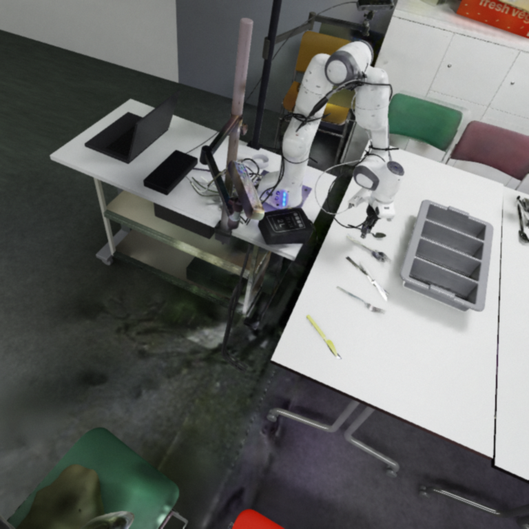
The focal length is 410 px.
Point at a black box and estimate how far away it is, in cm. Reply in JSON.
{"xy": [281, 228], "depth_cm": 164.2}
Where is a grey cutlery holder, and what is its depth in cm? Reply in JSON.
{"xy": [459, 262], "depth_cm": 169.5}
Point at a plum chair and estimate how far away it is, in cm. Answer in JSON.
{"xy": [515, 147], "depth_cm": 251.5}
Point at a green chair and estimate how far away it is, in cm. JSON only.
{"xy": [426, 123], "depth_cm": 267.8}
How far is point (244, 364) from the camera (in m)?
2.126
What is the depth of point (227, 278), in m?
2.179
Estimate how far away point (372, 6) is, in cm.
181.1
